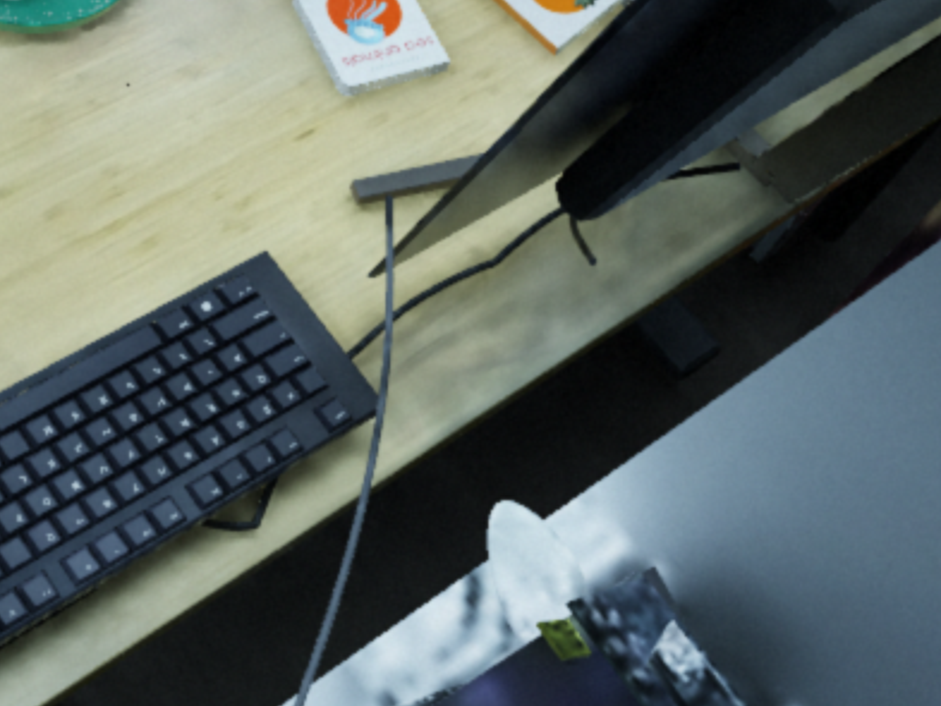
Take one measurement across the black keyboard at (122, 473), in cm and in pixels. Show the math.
Physical span ≈ 13.1 cm
Edges: (55, 362), (165, 543)
Span in pixels = √((165 - 55)² + (543 - 362)²) = 212 px
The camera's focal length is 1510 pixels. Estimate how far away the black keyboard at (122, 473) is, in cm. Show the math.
Distance from the camera = focal length × physical span / span in pixels = 1510 × 13.1 / 212 = 93.3 cm
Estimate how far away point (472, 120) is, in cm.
114.2
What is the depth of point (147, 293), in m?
1.02
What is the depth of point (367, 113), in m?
1.13
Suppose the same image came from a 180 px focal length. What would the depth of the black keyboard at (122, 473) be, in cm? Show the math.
Distance from the camera = focal length × physical span / span in pixels = 180 × 13.1 / 212 = 11.1 cm
